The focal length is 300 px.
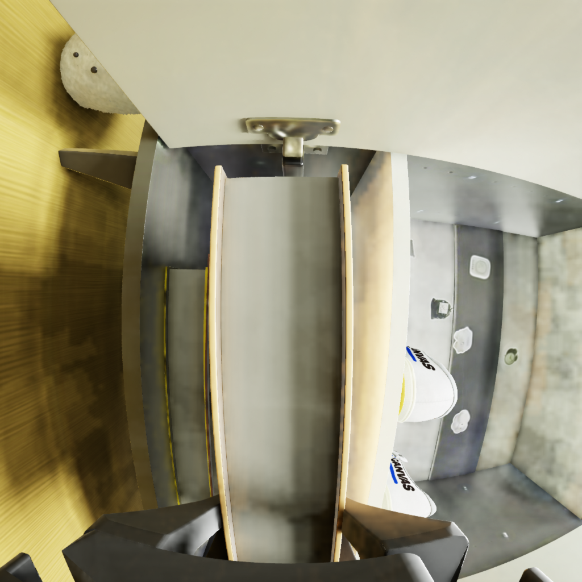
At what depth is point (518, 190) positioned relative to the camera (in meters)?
0.288

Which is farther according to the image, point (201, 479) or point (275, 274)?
point (201, 479)

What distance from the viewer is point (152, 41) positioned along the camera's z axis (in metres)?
0.099

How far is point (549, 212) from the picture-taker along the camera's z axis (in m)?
0.333

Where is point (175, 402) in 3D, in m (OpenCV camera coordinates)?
(-0.105, 0.102, 0.250)

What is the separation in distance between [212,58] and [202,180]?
0.712 ft

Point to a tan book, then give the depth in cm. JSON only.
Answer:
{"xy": [264, 384], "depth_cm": 8.1}

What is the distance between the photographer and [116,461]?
0.327 m

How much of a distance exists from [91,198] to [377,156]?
1.035ft

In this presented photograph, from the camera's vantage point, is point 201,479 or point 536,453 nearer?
point 201,479

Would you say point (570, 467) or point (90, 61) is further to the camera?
point (570, 467)

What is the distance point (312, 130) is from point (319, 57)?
7.2 centimetres

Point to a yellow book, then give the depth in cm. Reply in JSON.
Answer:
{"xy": [196, 477], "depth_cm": 24.9}

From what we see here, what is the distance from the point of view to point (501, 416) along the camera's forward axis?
0.489 metres

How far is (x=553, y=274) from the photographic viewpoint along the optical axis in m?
0.441

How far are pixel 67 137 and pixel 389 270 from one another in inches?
13.34

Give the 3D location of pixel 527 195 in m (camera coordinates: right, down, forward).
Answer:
(0.308, -0.124, 0.296)

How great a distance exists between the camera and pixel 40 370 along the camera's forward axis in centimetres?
21.2

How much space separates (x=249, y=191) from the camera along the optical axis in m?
0.084
